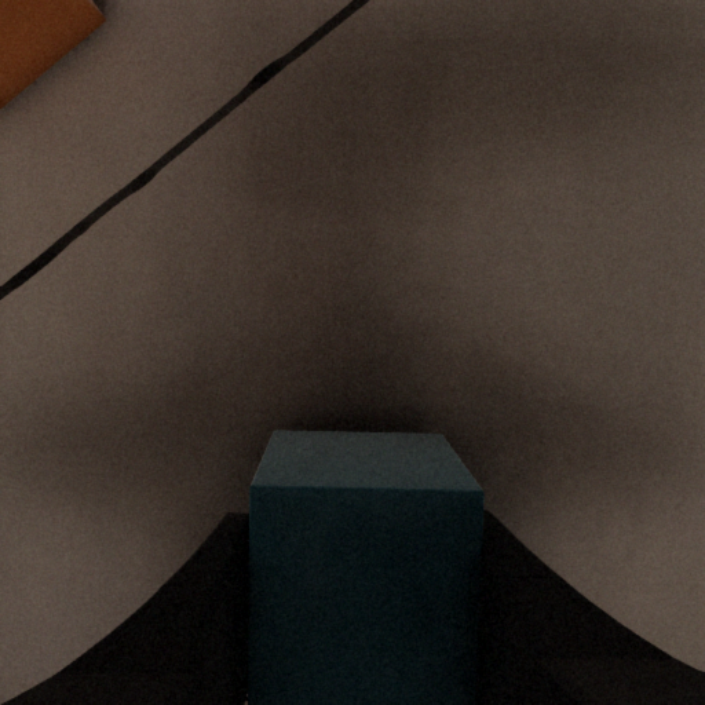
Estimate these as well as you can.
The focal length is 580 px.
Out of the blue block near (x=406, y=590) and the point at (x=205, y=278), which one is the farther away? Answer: point at (x=205, y=278)
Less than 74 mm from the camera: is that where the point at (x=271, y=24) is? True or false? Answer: False
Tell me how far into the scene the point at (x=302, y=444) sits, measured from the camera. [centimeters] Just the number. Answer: 12.5
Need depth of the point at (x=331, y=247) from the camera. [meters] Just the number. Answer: 0.139
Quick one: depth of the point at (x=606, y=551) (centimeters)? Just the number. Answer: 15.2
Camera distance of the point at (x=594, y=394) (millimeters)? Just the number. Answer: 145
